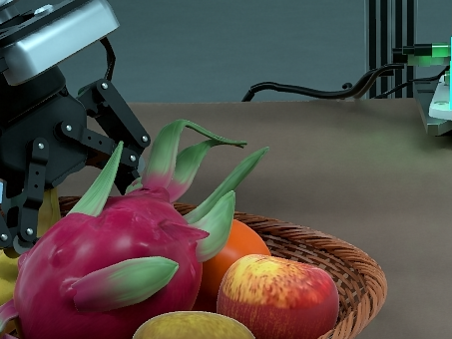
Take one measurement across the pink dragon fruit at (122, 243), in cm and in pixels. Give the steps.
Physical size ≈ 9.0 cm
Opposite edges: (67, 214), (200, 285)
Size in pixels = √((200 − 67)² + (285 − 214)²) = 151 px
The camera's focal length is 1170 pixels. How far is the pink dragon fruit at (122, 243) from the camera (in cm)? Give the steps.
Depth = focal length × physical size / size in pixels = 1170 × 9.0 / 151 = 69.7 cm
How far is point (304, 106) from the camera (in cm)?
135.5
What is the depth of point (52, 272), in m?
0.67
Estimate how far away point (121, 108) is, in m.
0.83
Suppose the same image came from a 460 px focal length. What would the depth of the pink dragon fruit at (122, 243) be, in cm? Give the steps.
Depth = focal length × physical size / size in pixels = 460 × 9.0 / 151 = 27.4 cm
